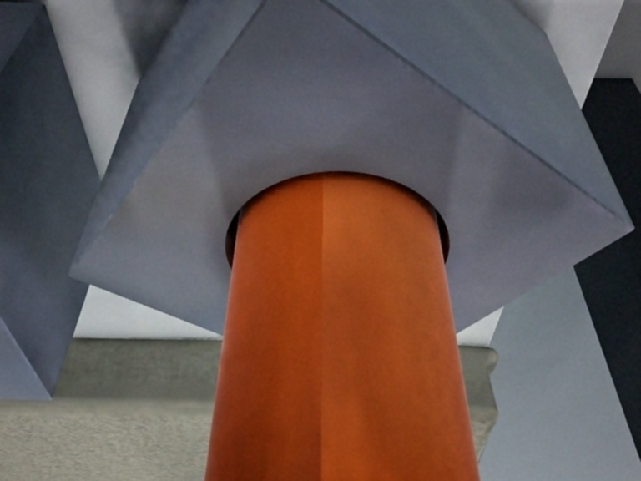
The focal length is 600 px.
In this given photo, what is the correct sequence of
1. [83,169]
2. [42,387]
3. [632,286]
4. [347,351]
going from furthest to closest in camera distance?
[632,286]
[83,169]
[42,387]
[347,351]

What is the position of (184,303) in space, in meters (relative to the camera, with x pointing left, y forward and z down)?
(0.034, 0.148, 0.015)

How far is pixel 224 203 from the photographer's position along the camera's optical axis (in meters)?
0.12

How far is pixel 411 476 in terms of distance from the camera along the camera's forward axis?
0.08 meters

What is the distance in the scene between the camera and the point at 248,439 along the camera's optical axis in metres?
0.09

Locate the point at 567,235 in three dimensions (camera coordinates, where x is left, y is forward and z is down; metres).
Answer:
(-0.053, 0.129, -0.001)

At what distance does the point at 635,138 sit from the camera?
0.94 meters

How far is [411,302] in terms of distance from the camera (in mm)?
102

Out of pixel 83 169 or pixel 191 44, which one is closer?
pixel 191 44

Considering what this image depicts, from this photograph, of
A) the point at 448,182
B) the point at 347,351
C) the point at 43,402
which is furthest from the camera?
the point at 43,402

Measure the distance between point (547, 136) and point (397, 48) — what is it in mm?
43

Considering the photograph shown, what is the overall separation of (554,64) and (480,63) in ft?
0.17

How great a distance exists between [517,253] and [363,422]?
65mm

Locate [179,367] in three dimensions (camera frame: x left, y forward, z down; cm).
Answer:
(6.9, 29.7, 6.3)

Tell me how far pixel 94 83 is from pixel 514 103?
0.14 m

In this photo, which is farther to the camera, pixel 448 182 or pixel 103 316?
pixel 103 316

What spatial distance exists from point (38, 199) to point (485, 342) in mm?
223

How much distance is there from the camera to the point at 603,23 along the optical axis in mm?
178

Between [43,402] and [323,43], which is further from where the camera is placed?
[43,402]

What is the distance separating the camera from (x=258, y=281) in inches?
4.25

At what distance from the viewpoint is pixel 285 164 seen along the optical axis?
0.376 feet

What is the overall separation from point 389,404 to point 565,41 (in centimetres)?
14.2

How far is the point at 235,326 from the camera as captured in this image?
107 mm
